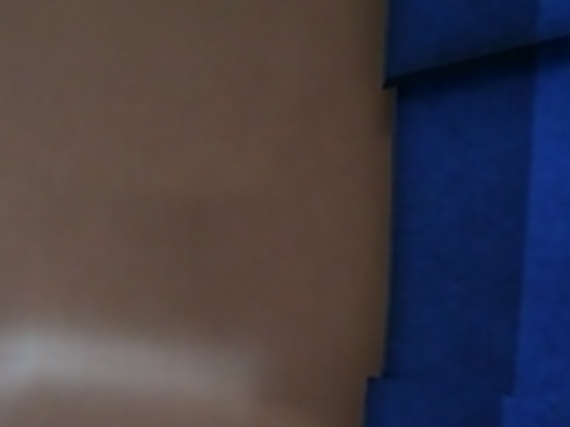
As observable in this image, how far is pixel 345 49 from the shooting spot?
95mm

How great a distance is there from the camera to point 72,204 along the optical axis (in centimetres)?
12.8

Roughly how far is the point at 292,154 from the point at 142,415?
0.082m

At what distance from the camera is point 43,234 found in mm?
133

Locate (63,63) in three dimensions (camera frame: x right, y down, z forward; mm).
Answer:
(-50, -35, 127)

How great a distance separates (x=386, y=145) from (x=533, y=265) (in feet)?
0.131

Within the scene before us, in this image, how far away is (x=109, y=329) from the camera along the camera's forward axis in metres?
0.126

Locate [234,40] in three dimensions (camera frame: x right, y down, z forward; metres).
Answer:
(-0.008, -0.038, 0.106)

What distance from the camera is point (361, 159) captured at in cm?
9.4

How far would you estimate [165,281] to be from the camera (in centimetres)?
11.8

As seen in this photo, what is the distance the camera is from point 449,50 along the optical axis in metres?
0.076

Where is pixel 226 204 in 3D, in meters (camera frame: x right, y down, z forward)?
(-0.012, -0.001, 0.109)

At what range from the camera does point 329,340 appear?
0.326 feet

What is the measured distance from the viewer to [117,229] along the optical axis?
4.85 inches

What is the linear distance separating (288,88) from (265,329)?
0.056 metres
